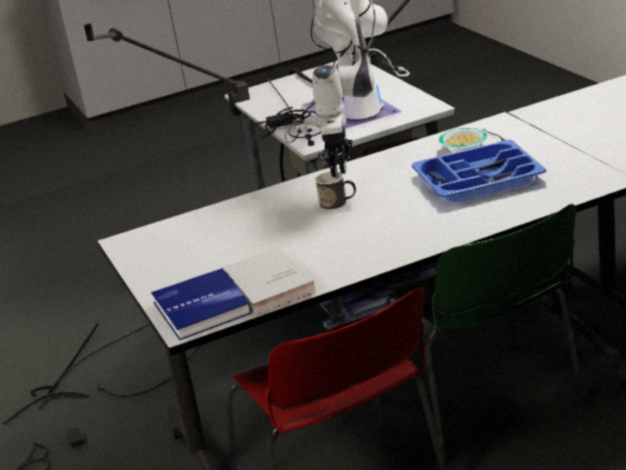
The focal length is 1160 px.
camera depth of the white book @ 275,290 - 3.13 meters
spatial distance the blue book @ 209,297 to the red chair @ 291,380 - 0.34 meters
Euclidean distance the white book @ 275,290 to the blue tray @ 462,186 - 0.76 meters
the green chair @ 490,275 depth - 3.32 meters
the blue book @ 209,297 distance to camera - 3.15 meters
depth to the blue tray @ 462,186 - 3.55 meters
closer to viewer the surface at 102,259 vs the red chair @ 291,380 - the red chair @ 291,380
